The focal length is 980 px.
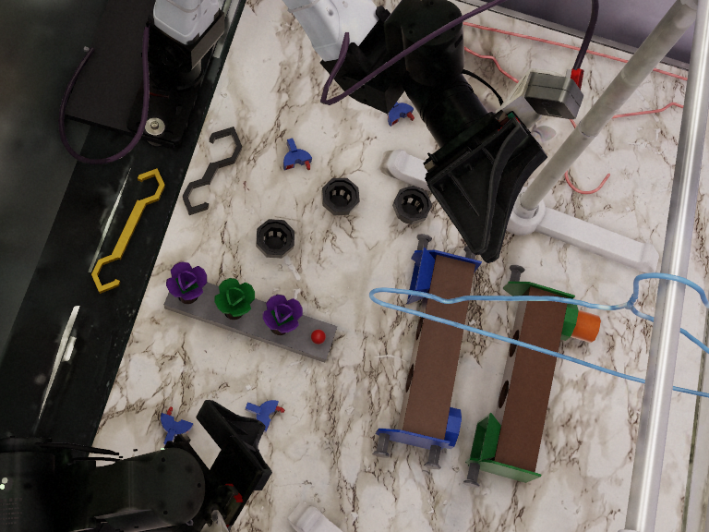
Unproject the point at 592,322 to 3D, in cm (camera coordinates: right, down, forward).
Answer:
(29.5, 7.1, 120.7)

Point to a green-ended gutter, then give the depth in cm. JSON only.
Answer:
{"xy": [521, 428], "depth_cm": 114.5}

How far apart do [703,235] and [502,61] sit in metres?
0.37

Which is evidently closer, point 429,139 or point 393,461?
point 393,461

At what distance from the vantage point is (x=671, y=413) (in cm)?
123.2

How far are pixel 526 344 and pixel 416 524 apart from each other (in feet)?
1.16

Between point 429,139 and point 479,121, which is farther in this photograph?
point 429,139

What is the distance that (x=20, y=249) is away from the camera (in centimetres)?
119.1

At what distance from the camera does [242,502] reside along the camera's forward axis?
83.7 cm

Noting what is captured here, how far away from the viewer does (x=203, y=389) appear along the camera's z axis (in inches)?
45.87

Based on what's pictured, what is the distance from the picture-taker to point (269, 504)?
113.2cm

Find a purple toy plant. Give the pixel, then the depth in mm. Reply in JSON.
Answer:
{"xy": [181, 284], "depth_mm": 1127}

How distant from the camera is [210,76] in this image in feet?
4.27

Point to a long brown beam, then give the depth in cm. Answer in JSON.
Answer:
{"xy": [438, 372], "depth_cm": 115.4}

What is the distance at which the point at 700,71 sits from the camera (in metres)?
0.75

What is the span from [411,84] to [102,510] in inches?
19.33

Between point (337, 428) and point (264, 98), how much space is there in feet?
1.46

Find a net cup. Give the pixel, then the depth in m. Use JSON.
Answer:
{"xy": [269, 250], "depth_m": 1.195}

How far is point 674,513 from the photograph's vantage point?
1190mm

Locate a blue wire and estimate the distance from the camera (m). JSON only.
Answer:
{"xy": [644, 316], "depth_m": 0.779}

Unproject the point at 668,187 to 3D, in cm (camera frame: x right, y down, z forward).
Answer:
(43.4, -10.8, 133.9)

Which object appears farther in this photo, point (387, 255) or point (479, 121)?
point (387, 255)

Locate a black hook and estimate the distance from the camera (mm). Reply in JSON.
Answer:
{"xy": [200, 207], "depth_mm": 1228}
